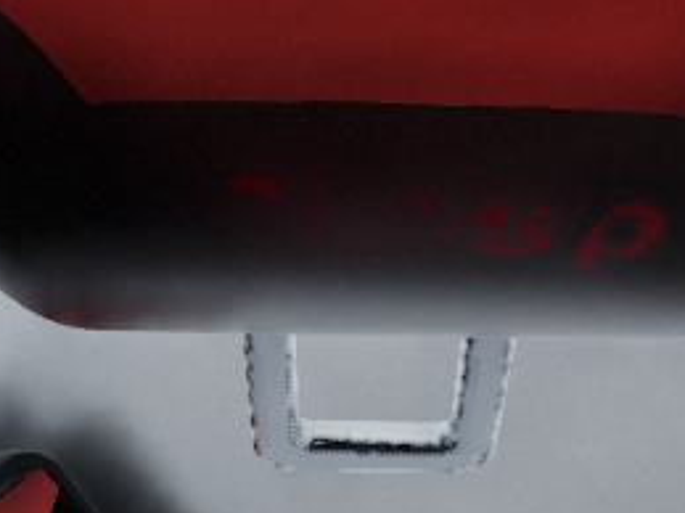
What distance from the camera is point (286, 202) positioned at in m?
0.08

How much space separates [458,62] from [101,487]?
18.5 cm

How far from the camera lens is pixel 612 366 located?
178 millimetres

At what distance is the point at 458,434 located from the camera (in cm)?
13.5

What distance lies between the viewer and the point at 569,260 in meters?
0.08

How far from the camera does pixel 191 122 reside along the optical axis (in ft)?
0.24

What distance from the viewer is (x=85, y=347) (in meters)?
0.23

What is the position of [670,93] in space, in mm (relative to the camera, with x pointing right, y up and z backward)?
(14, 7, -70)

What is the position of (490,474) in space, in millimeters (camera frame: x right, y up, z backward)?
(18, -26, -199)

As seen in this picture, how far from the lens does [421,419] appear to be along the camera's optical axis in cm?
19.9

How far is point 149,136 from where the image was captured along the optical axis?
7.3 centimetres

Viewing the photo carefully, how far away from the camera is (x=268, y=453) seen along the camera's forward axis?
0.14 m

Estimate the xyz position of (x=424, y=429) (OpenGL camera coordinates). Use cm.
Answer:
(0.7, -1.5, -13.9)
